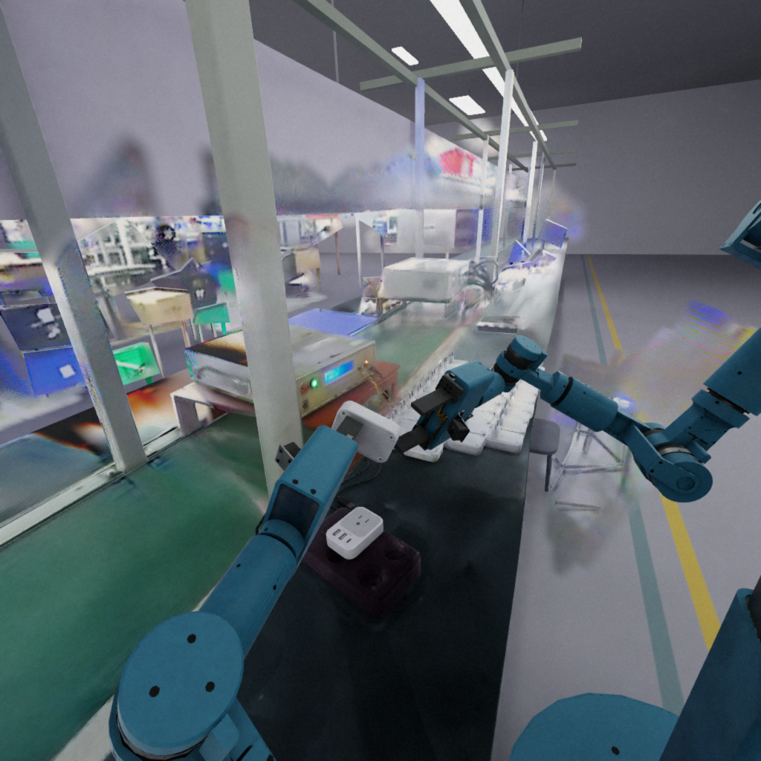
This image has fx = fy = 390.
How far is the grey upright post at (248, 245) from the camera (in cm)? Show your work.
Physical size: about 7.1 cm
Endpoints: (229, 249), (280, 240)
Size in pixels = sqrt((280 - 229)^2 + (249 - 240)^2) = 52 px
Depth = focal length * physical size / size in pixels = 390 * 7.1 / 52 = 53.2 cm
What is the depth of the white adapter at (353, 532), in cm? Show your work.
Physical size: about 8.7 cm
Endpoints: (334, 550), (374, 513)
Size in pixels = sqrt((374 - 334)^2 + (550 - 513)^2) = 54 px
Depth = focal length * physical size / size in pixels = 390 * 8.7 / 54 = 62.8 cm
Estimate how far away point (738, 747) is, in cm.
38.8
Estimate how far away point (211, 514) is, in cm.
75.4
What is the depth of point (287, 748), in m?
0.413
